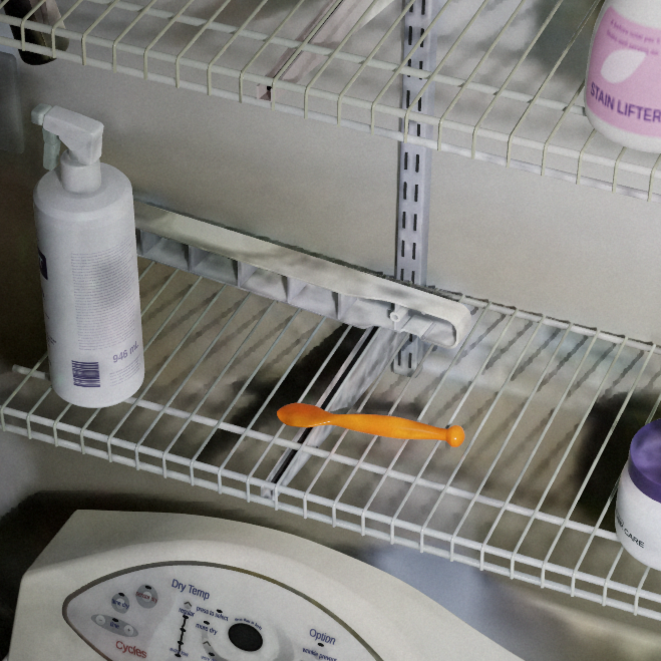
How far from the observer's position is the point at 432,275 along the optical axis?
6.864 feet

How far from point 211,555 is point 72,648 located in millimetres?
170

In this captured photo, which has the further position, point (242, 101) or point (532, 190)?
point (532, 190)

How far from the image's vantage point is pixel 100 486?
2442 millimetres

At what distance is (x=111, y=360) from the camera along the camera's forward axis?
6.229 ft

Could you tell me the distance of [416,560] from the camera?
2.317 meters

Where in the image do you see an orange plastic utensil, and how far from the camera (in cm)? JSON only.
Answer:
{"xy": [308, 415], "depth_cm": 191.3}

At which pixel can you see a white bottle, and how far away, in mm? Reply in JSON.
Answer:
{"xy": [85, 264], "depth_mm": 1833}

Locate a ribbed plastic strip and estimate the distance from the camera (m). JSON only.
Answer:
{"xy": [213, 254], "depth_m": 2.103}

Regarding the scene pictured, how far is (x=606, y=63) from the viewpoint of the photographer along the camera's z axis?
1530 millimetres

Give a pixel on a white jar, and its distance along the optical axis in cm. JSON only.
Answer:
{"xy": [640, 519], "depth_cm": 175.7}

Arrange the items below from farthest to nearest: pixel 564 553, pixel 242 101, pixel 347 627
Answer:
pixel 564 553
pixel 347 627
pixel 242 101

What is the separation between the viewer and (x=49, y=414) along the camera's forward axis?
7.896ft

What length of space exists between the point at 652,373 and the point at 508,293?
0.148 meters

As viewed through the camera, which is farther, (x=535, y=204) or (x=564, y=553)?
(x=564, y=553)

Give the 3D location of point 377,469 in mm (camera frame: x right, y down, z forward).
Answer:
(38, 114, 1876)

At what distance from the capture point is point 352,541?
7.670ft

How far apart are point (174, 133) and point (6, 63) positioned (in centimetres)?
17.2

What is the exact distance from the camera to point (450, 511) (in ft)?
7.408

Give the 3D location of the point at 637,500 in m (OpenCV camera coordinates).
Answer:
(0.234, 0.129, 1.756)

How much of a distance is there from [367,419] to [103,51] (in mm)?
446
